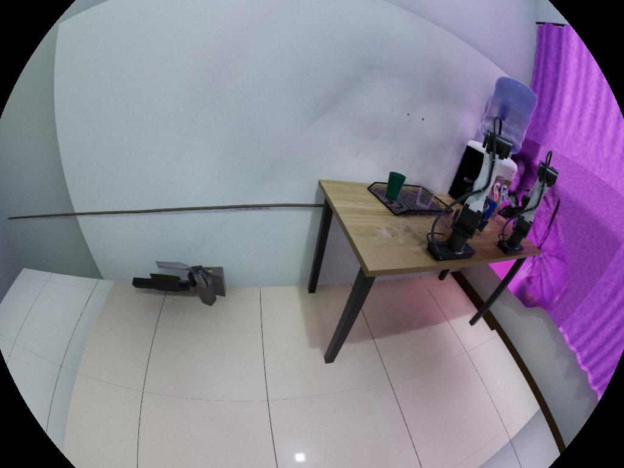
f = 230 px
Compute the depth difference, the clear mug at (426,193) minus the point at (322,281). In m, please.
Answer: About -0.551 m.
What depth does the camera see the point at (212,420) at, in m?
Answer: About 0.674 m.
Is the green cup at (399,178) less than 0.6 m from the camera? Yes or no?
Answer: No.
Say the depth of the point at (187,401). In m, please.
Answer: About 0.712 m.
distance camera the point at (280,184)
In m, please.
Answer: About 1.021 m.
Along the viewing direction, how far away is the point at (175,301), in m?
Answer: About 1.141 m.
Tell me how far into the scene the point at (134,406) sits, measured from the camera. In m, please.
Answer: About 0.595 m.
